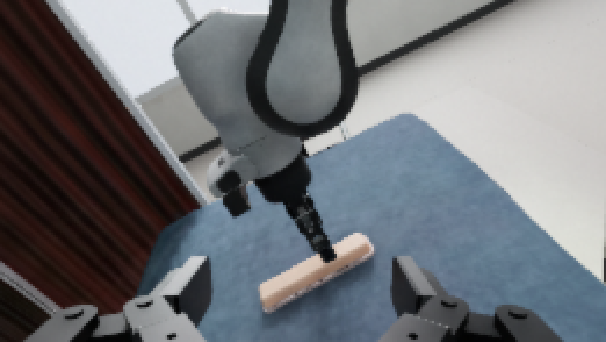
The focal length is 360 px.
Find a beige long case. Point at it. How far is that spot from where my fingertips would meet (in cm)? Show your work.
Where the fingertips would meet: pixel (301, 274), depth: about 16.3 cm
Beige long case: pixel (312, 278), depth: about 57.2 cm
Ahead = object depth - fingertip depth = 57.2 - 16.3 = 40.9 cm
Right of the fingertips: about 0.3 cm
Down from the fingertips: about 8.4 cm
Straight-line distance = sqrt(ahead^2 + right^2 + down^2) = sqrt(40.9^2 + 0.3^2 + 8.4^2) = 41.8 cm
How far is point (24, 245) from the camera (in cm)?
88.4
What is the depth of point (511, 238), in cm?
49.6
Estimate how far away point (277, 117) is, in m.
0.319
